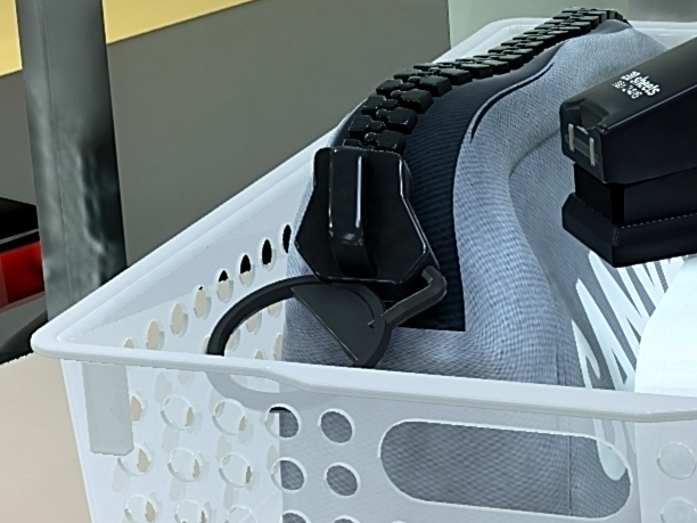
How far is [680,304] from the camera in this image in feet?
2.02

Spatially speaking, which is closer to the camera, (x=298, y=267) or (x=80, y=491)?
(x=298, y=267)

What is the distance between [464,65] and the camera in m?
0.70

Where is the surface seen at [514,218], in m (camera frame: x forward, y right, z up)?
(0.652, 0.037, 0.010)

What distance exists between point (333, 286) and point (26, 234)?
6.421 ft

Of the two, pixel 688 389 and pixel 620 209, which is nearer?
pixel 688 389

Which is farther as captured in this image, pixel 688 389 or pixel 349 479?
pixel 349 479

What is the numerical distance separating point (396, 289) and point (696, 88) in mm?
79

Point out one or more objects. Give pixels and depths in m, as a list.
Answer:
- black stapler [640,158]: 0.636 m

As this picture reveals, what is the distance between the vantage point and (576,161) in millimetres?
652

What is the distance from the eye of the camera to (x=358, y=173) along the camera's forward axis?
63.9 cm

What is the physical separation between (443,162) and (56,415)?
0.17 meters

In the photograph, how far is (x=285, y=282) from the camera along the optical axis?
2.098 feet

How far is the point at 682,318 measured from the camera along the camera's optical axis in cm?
60.8

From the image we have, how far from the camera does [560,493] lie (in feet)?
2.08

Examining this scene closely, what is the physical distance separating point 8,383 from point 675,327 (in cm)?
26.5

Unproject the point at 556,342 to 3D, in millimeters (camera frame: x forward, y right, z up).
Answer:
(640, 46, -18)

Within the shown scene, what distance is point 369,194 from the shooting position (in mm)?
646
